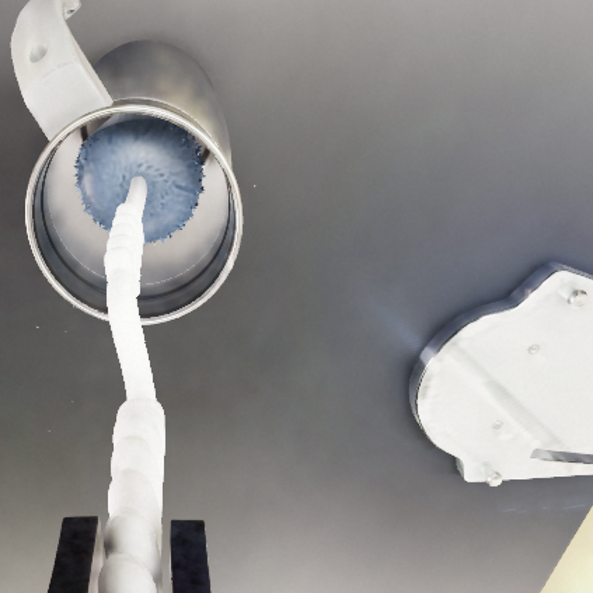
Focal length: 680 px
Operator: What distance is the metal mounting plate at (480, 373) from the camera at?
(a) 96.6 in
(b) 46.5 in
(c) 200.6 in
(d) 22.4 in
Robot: (d) 22.4 in
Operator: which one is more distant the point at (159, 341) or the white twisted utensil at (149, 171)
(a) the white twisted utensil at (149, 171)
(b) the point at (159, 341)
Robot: (b) the point at (159, 341)
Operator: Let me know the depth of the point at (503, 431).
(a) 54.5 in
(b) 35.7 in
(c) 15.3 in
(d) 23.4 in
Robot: (d) 23.4 in
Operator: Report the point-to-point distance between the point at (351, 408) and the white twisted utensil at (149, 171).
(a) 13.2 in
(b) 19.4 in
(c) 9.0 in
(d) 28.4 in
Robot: (a) 13.2 in
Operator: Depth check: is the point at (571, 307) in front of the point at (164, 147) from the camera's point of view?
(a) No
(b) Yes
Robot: (a) No
